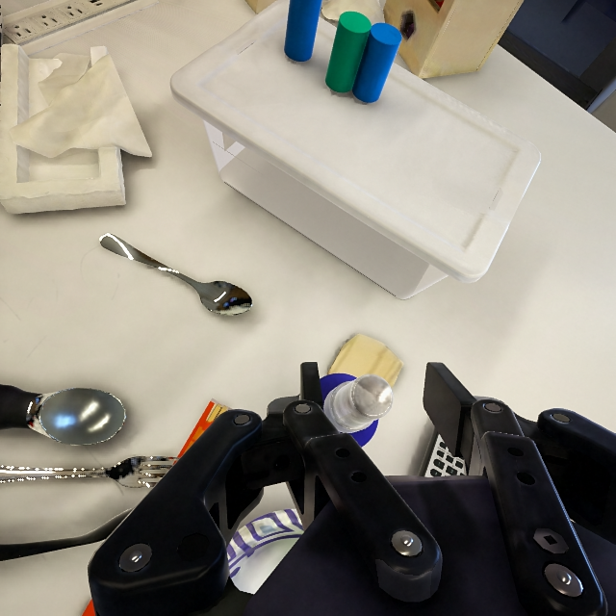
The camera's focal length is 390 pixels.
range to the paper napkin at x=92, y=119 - 17.0 in
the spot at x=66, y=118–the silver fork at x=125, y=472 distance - 14.8 in
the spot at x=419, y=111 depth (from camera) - 16.0 in
